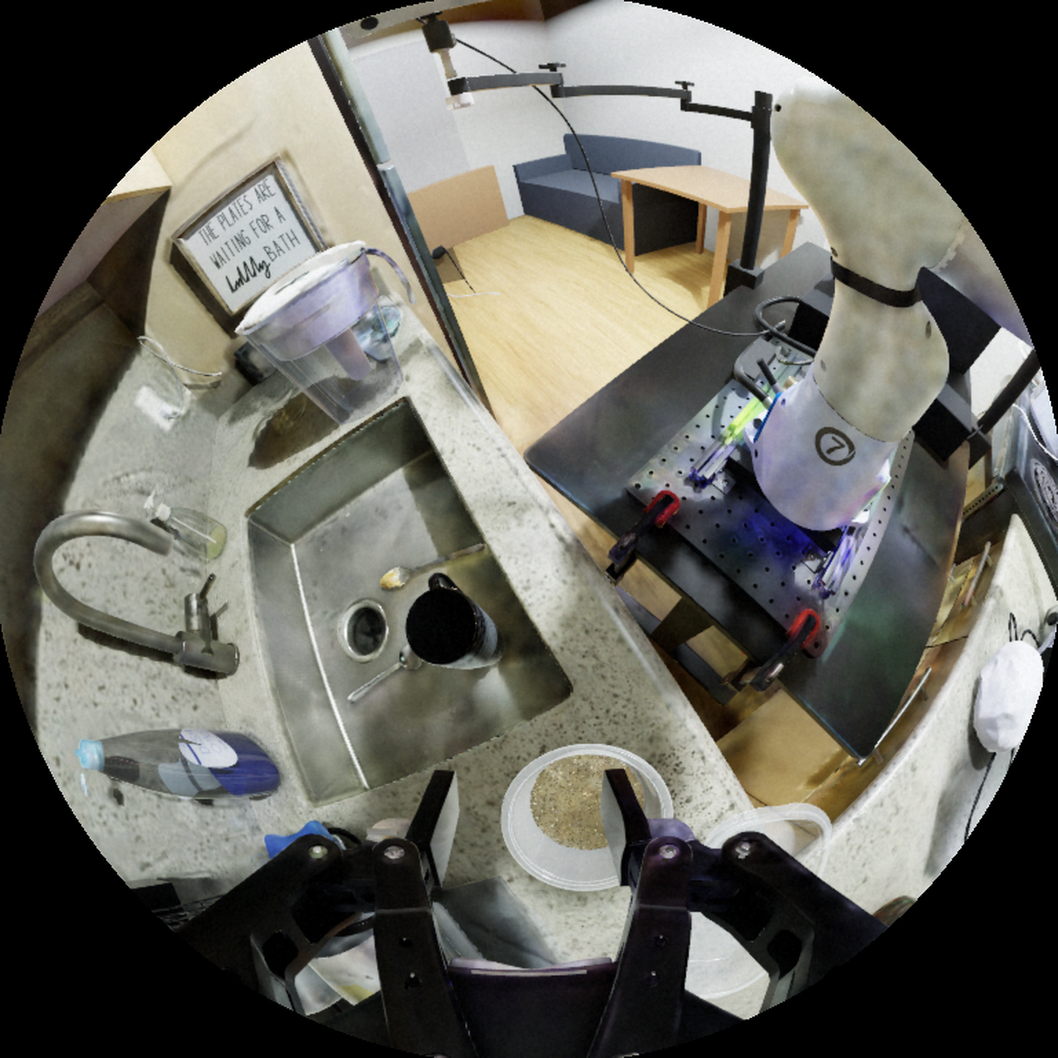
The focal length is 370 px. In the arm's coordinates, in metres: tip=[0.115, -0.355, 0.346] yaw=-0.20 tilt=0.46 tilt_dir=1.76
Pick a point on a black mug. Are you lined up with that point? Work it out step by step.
Black mug: at (464, 627)
Where the gripper would land: (574, 723)
Error right in the picture ≈ -0.161 m
Error up in the picture ≈ 0.121 m
Picture right, in the arm's axes = (cos(yaw), sin(yaw)) = (cos(-0.20), sin(-0.20)) = (0.980, -0.199)
Picture up, in the arm's axes = (-sin(yaw), cos(yaw)) = (0.199, 0.980)
Move = error right × picture right + error up × picture up = -0.161 × (0.980, -0.199) + 0.121 × (0.199, 0.980) = (-0.134, 0.151) m
Target = tip + move = (0.115, -0.355) + (-0.134, 0.151) = (-0.019, -0.204) m
Length of the move = √((-0.134)² + 0.151²) = 0.202 m
Lined up (within 0.02 m)? 0.202 ≥ 0.02, so no
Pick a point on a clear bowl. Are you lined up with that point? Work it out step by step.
Clear bowl: at (601, 874)
Where the gripper would land: (574, 723)
Error right in the picture ≈ 0.027 m
Error up in the picture ≈ -0.139 m
Picture right, in the arm's axes = (cos(yaw), sin(yaw)) = (cos(-0.20), sin(-0.20)) = (0.980, -0.199)
Picture up, in the arm's axes = (-sin(yaw), cos(yaw)) = (0.199, 0.980)
Move = error right × picture right + error up × picture up = 0.027 × (0.980, -0.199) + (-0.139) × (0.199, 0.980) = (-0.001, -0.142) m
Target = tip + move = (0.115, -0.355) + (-0.001, -0.142) = (0.114, -0.497) m
Length of the move = √((-0.001)² + (-0.142)²) = 0.142 m
Lined up (within 0.02 m)? 0.142 ≥ 0.02, so no
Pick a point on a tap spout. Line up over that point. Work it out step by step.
Tap spout: at (110, 526)
Where the gripper would land: (574, 723)
Error right in the picture ≈ -0.358 m
Error up in the picture ≈ 0.109 m
Picture right, in the arm's axes = (cos(yaw), sin(yaw)) = (cos(-0.20), sin(-0.20)) = (0.980, -0.199)
Picture up, in the arm's axes = (-sin(yaw), cos(yaw)) = (0.199, 0.980)
Move = error right × picture right + error up × picture up = -0.358 × (0.980, -0.199) + 0.109 × (0.199, 0.980) = (-0.329, 0.178) m
Target = tip + move = (0.115, -0.355) + (-0.329, 0.178) = (-0.214, -0.177) m
Length of the move = √((-0.329)² + 0.178²) = 0.374 m
Lined up already (within 0.02 m)? 0.374 ≥ 0.02, so no
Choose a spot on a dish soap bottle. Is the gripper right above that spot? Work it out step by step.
Dish soap bottle: at (222, 768)
Where the gripper would land: (574, 723)
Error right in the picture ≈ -0.388 m
Error up in the picture ≈ -0.107 m
Picture right, in the arm's axes = (cos(yaw), sin(yaw)) = (cos(-0.20), sin(-0.20)) = (0.980, -0.199)
Picture up, in the arm's axes = (-sin(yaw), cos(yaw)) = (0.199, 0.980)
Move = error right × picture right + error up × picture up = -0.388 × (0.980, -0.199) + (-0.107) × (0.199, 0.980) = (-0.402, -0.028) m
Target = tip + move = (0.115, -0.355) + (-0.402, -0.028) = (-0.287, -0.383) m
Length of the move = √((-0.402)² + (-0.028)²) = 0.403 m
Lined up (within 0.02 m)? 0.403 ≥ 0.02, so no
